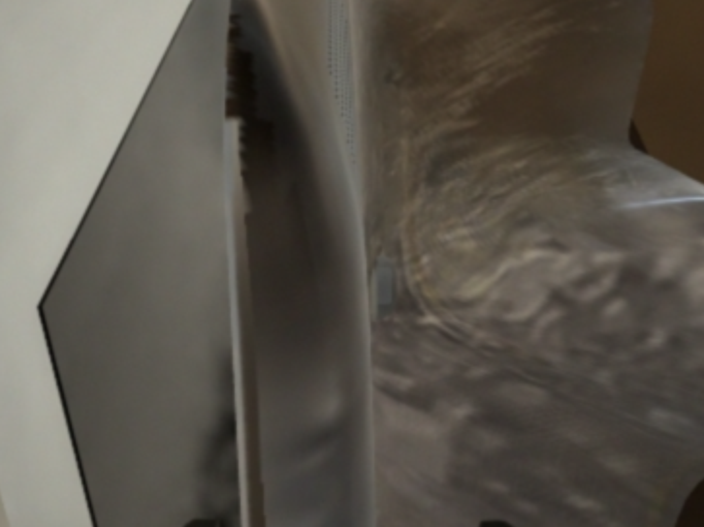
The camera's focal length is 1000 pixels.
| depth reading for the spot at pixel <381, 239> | 20.8 cm. |
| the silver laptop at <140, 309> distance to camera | 12.8 cm. |
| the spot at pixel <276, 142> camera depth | 6.8 cm. |
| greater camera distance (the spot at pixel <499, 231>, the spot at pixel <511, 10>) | The spot at pixel <511, 10>. |
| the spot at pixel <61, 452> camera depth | 9.4 cm. |
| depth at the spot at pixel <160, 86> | 15.2 cm. |
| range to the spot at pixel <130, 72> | 13.5 cm. |
